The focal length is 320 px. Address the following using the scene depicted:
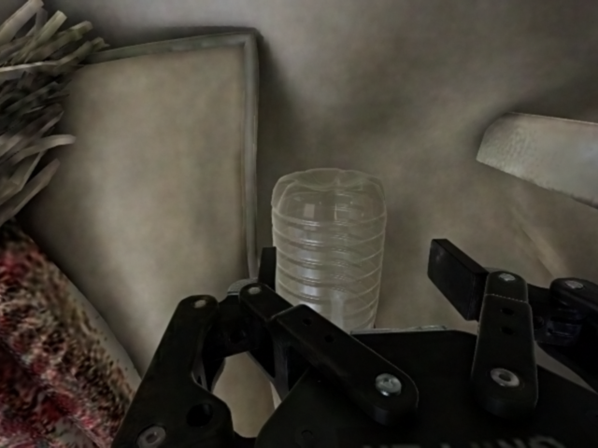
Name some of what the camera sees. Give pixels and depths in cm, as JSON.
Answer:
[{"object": "white chair", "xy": [590, 160], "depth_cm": 13.3}]

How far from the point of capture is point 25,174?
11.1 cm

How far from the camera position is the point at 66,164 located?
12.4cm

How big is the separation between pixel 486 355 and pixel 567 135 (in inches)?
4.66

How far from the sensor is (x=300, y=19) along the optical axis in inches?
5.24

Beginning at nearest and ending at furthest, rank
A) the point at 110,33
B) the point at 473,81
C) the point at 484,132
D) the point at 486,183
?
the point at 110,33 → the point at 473,81 → the point at 484,132 → the point at 486,183

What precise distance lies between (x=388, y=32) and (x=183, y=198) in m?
0.11

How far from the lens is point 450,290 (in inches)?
5.71

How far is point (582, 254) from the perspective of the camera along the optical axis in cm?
24.0

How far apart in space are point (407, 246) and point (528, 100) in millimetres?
117

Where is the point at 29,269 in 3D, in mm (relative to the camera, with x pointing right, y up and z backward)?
(-101, -17, -115)

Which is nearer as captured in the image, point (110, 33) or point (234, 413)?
point (110, 33)

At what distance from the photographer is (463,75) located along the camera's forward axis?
0.524ft

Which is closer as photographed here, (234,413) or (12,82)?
(12,82)

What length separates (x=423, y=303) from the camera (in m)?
0.27

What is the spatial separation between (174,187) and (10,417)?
0.11 meters

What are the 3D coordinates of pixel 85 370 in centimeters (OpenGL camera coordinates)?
(-8.8, -6.0, -12.7)

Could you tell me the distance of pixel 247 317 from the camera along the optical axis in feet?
0.36
